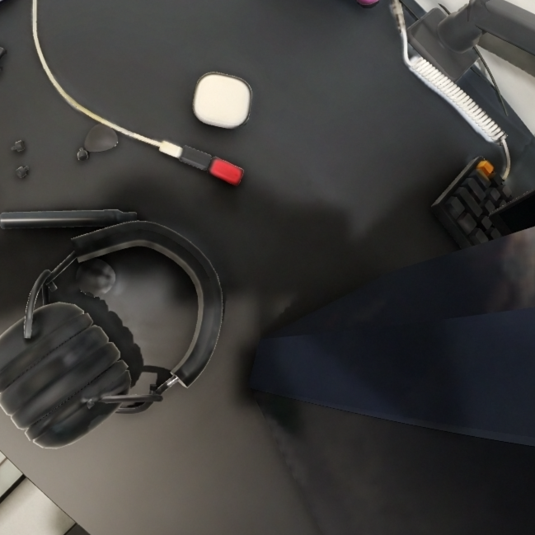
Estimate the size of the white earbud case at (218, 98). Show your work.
Actual size ≈ 5.8 cm
Opposite edges: (194, 94), (250, 105)
Size in the image = √((250 - 194)² + (105 - 94)²) = 57 px
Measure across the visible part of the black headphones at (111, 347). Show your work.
Actual size ≈ 14.6 cm
Opposite edges: (65, 259), (145, 410)
Size in the image = √((145 - 65)² + (410 - 259)²) = 171 px
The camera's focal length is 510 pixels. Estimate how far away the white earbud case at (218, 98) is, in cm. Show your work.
Distance from the camera = focal length × actual size / size in the image = 510 × 5.8 / 57 = 51.9 cm
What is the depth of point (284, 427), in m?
0.412
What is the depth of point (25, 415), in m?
0.346
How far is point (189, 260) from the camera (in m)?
0.445
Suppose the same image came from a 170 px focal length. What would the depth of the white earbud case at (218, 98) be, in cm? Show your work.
Distance from the camera = focal length × actual size / size in the image = 170 × 5.8 / 57 = 17.3 cm
